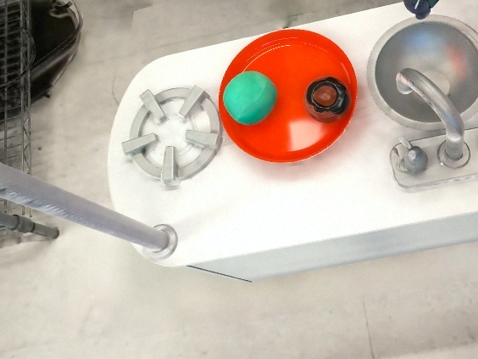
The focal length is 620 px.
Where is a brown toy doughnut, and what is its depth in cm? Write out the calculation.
Pixel: (327, 94)
Edges: (311, 83), (343, 116)
Size in the image = sqrt((343 - 311)^2 + (116 - 83)^2) = 46 px
Physical size ≈ 5.9 cm
Depth = focal length * physical size / size in the image = 620 * 5.9 / 46 = 79.5 cm
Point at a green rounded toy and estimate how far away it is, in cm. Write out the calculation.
Pixel: (245, 96)
Edges: (231, 116), (268, 78)
Size in the image = sqrt((268 - 231)^2 + (116 - 78)^2) = 53 px
Physical size ≈ 6.7 cm
Depth = focal length * physical size / size in the image = 620 * 6.7 / 53 = 78.4 cm
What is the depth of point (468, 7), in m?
0.84
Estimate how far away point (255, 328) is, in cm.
116.9
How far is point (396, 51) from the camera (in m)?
0.86
